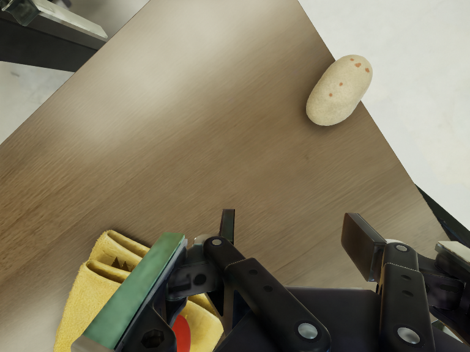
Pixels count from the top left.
Input: What's the left-right and up-down distance between where the gripper is pointing and the beige potato at (x=343, y=87)?
Output: right: 5.2 cm, up: 8.2 cm
Input: How far forward of the tool tip is the beige potato at (x=343, y=87), along the tool axis?
Output: approx. 6.9 cm
Input: How far to the left or right of where the gripper is pointing is the point at (x=97, y=137)?
Output: left: 17.0 cm
Input: Where is the point at (x=67, y=247) left-right relative to the gripper fingers, and how far?
Output: left: 22.0 cm
Input: The point at (x=148, y=207) sits on which side of the fingers, left or right?
Output: left
